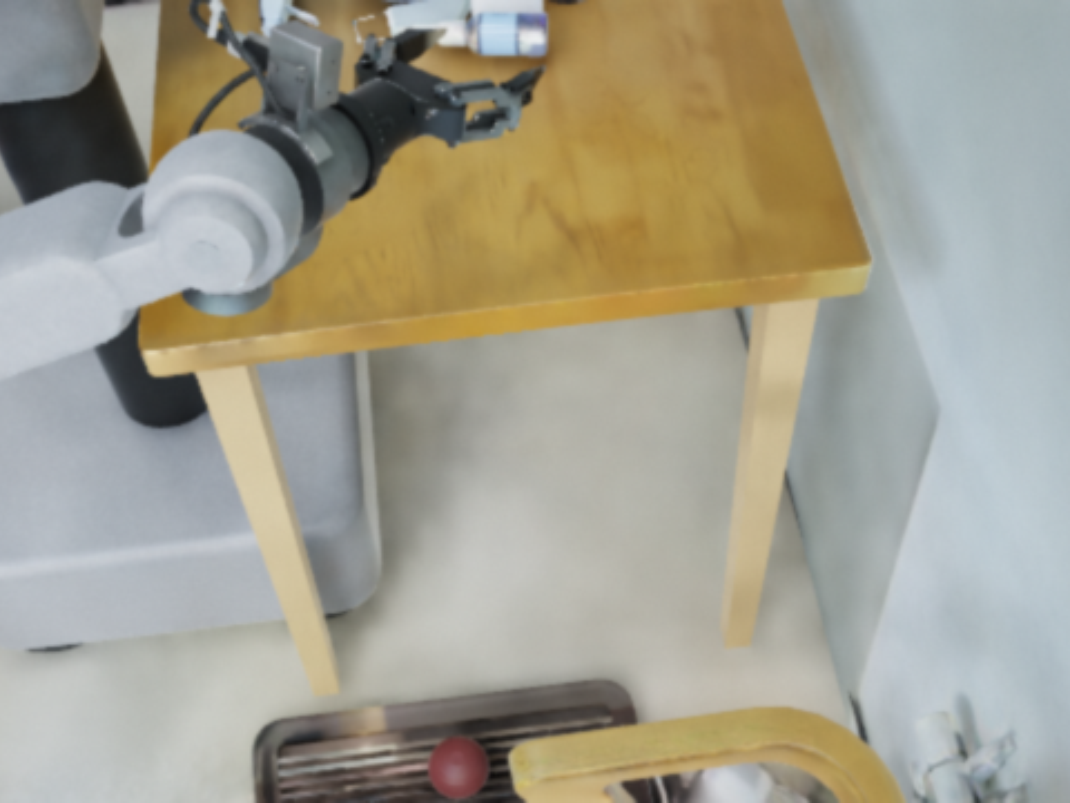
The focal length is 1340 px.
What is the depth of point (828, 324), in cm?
154.3
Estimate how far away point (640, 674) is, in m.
1.675
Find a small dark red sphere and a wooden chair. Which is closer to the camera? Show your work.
Small dark red sphere: pixel (446, 761), depth ≈ 154.4 cm
Wooden chair: pixel (828, 750), depth ≈ 89.7 cm
Comparison: 89.7 < 154.4
Closer: wooden chair
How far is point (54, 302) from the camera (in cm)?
80.1
